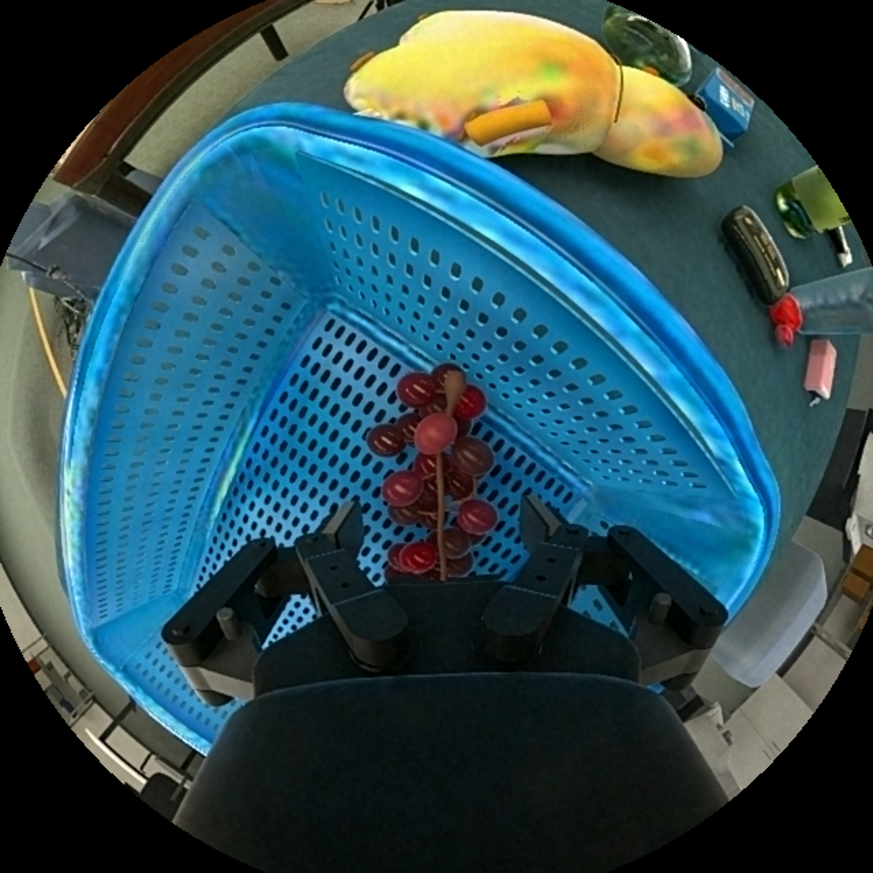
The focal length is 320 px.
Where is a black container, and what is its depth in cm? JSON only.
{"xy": [753, 261], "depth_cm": 12.6}
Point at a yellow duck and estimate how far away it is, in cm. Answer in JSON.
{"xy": [618, 119], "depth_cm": 8.8}
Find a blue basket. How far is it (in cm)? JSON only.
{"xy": [295, 231], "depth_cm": 10.5}
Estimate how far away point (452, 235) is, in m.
0.070
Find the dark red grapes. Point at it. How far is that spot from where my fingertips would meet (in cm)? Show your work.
Where the fingertips would meet: at (441, 516), depth ≈ 15.1 cm
Dark red grapes: at (459, 405), depth ≈ 13.7 cm
Forward = object depth - fingertip depth = 13.7 - 15.1 = -1.4 cm
Right of the fingertips ≈ 0.7 cm
Down from the fingertips ≈ -5.1 cm
Straight-line distance = sqrt(forward^2 + right^2 + down^2) = sqrt((-1.4)^2 + 0.7^2 + (-5.1)^2) = 5.3 cm
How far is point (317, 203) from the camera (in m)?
0.085
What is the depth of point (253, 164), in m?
0.068
